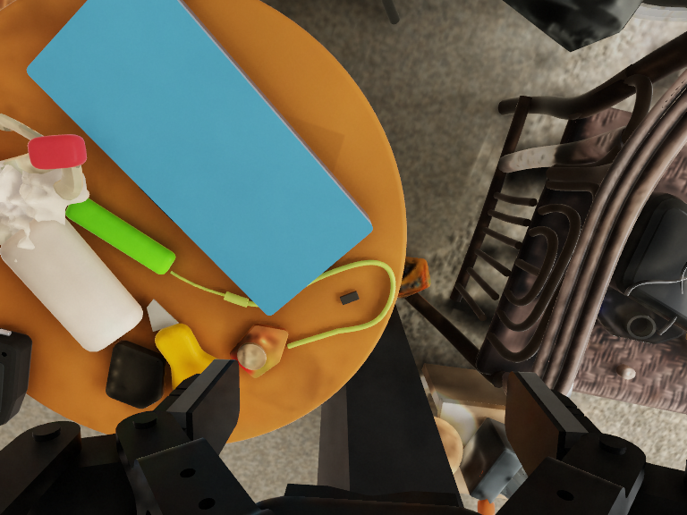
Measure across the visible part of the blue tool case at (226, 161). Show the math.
Real span ≈ 18.0 cm
Edge pixels: (78, 10), (330, 266)
Span in the image = √((330 - 78)² + (266 - 10)²) = 359 px
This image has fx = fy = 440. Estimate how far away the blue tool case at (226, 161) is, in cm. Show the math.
Depth = focal length × real span / span in the image = 440 × 18.0 / 359 = 22.1 cm
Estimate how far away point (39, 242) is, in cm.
25.9
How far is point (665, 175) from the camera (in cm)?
70.0
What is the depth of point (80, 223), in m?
0.27
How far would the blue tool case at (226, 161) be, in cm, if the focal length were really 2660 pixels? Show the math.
Depth = focal length × real span / span in the image = 2660 × 18.0 / 359 = 133.4 cm
